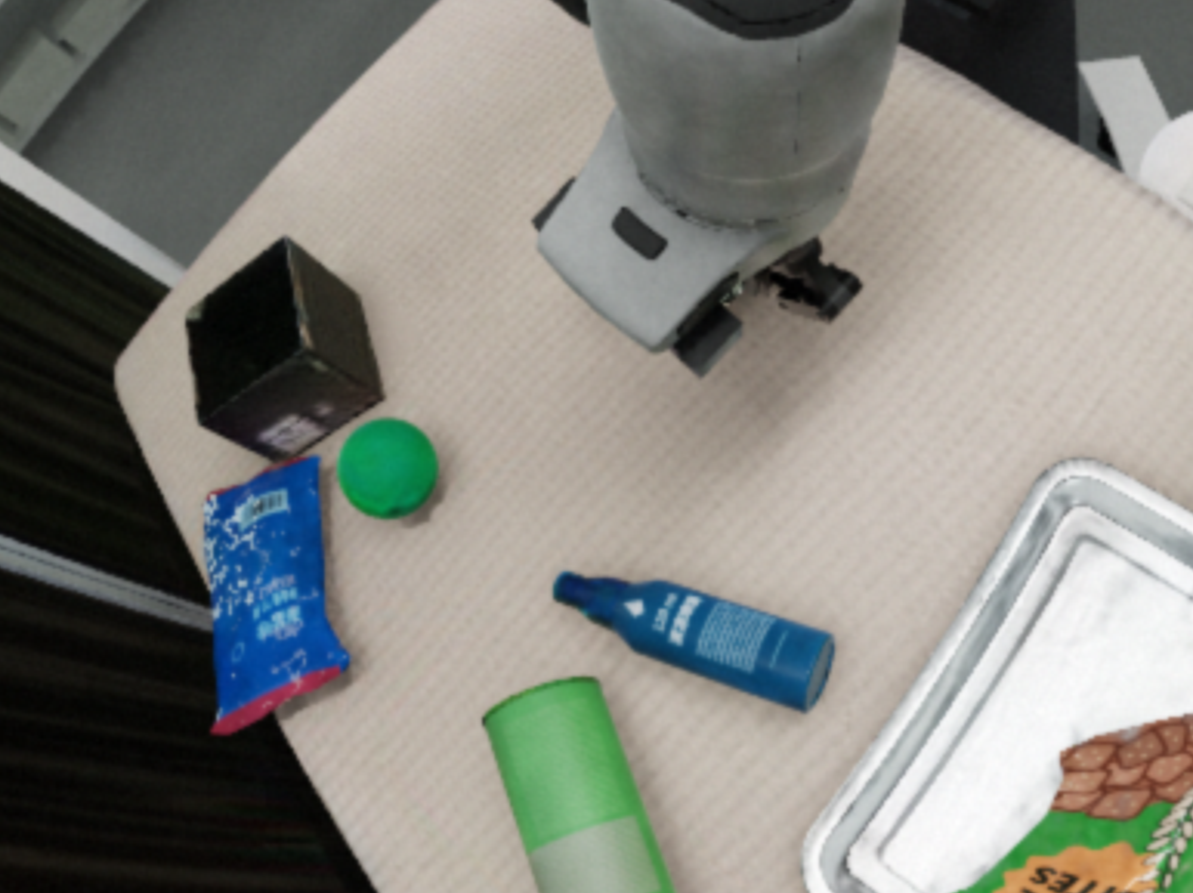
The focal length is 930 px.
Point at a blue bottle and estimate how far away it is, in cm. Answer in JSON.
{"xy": [805, 653], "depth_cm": 41.7}
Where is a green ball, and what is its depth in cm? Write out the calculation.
Position in the image: (378, 477)
Endpoints: (337, 468), (438, 468)
Size in pixels = 438 - 337 = 101 px
Actual size: about 6.3 cm
Distance from the camera = focal length * actual size / size in pixels = 930 * 6.3 / 101 = 58.0 cm
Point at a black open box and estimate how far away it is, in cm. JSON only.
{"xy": [288, 347], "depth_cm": 73.0}
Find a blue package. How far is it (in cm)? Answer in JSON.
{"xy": [254, 638], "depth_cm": 59.0}
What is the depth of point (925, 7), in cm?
54.6
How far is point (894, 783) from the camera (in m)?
0.41
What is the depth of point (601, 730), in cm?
45.2
